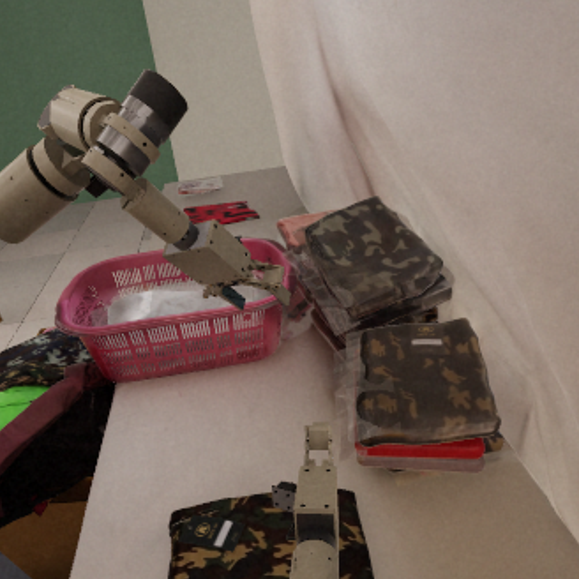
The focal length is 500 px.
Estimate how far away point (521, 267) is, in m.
0.474
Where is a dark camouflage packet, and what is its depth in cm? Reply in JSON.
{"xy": [398, 376], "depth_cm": 81.8}
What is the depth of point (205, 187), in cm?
233.1
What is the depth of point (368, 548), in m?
0.703
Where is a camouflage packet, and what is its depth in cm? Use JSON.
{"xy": [368, 276], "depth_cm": 95.5}
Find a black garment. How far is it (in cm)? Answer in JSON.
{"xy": [55, 451], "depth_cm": 95.2}
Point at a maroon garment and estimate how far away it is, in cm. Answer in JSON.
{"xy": [9, 449], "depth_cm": 92.6}
